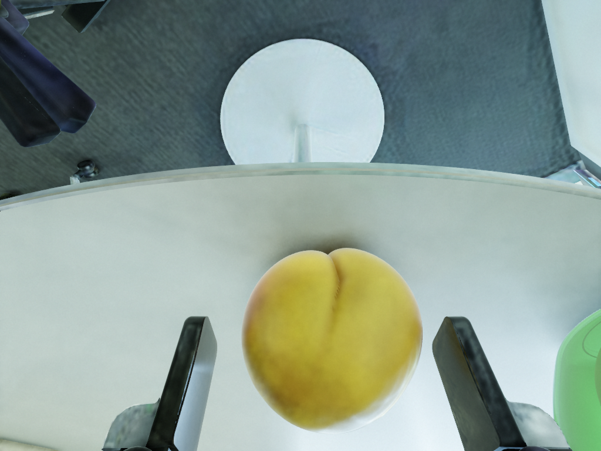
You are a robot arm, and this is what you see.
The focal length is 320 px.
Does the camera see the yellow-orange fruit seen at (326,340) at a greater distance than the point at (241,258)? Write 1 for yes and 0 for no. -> 0
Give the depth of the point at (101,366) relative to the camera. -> approximately 191mm
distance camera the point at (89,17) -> approximately 863mm
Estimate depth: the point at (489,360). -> approximately 190mm
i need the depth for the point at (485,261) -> approximately 134mm
